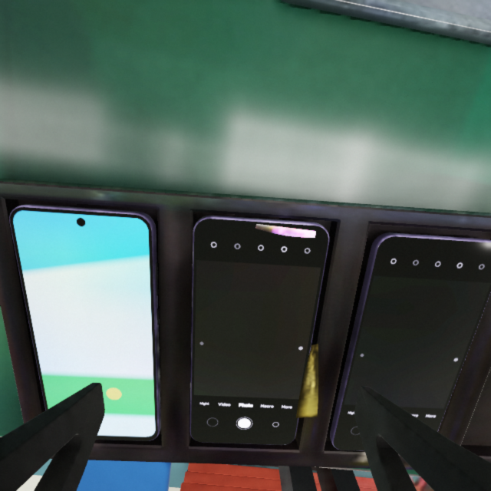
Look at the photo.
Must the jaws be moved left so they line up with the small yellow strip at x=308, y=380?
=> nope
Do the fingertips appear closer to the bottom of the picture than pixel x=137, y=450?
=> nope
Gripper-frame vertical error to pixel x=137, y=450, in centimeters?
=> down: 11.4 centimeters
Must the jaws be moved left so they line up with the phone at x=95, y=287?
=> yep
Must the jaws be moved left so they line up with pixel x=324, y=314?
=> nope
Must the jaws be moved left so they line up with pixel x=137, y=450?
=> yep
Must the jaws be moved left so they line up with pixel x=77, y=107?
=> yep
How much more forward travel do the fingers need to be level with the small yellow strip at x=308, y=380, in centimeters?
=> 6.6 centimeters
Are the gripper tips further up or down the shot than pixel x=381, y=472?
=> up
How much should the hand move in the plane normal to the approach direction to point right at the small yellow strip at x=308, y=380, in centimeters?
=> right: 4.8 centimeters, down: 5.4 centimeters
